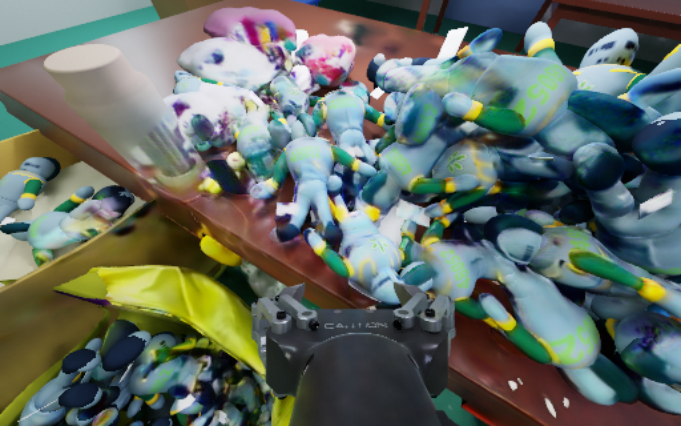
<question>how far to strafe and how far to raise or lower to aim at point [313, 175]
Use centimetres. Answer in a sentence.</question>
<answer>Lining up the fingers on point [313, 175] means moving them 5.7 centimetres left and 14.3 centimetres up.</answer>
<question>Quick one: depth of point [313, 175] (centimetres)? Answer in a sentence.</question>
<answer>From the look of it, point [313, 175] is 36.1 centimetres from the camera.</answer>
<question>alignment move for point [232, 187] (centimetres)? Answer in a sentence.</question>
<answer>Aligning the claw with point [232, 187] in the gripper's own frame takes 23.1 centimetres left and 13.2 centimetres up.</answer>
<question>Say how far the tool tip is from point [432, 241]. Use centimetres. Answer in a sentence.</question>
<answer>The straight-line distance between the gripper tips and point [432, 241] is 17.8 centimetres.</answer>
